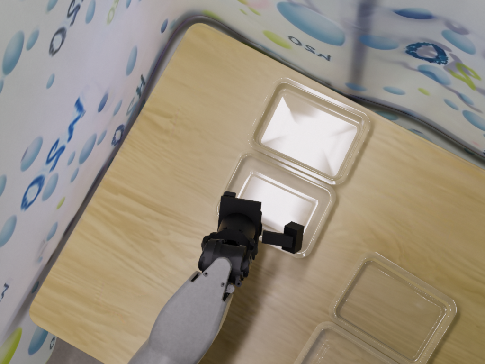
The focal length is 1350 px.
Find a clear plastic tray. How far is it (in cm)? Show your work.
Position in the image: (338, 131)
Opposite edges: (260, 108), (358, 153)
Size in pixels = √((358 - 260)² + (153 - 108)²) = 108 px
True size ≈ 18.2 cm
Depth = focal length · true size / size in pixels = 1350 · 18.2 / 108 = 227.5 cm
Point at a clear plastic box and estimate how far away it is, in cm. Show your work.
Position in the image: (382, 307)
Opposite edges: (344, 281), (440, 339)
Size in pixels = √((440 - 344)² + (339 - 281)²) = 112 px
True size ≈ 18.3 cm
Depth = focal length · true size / size in pixels = 1350 · 18.3 / 112 = 220.6 cm
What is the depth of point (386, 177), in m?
2.315
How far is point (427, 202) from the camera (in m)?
2.304
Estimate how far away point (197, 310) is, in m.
2.020
